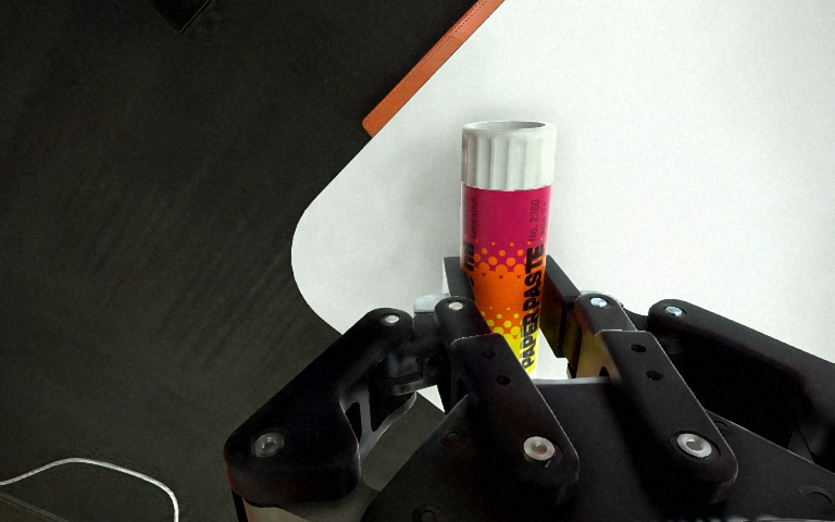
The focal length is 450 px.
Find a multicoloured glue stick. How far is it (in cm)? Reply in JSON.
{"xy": [501, 190], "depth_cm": 13.3}
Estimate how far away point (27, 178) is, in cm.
80.2
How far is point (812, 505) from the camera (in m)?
0.069
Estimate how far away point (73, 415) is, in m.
1.016
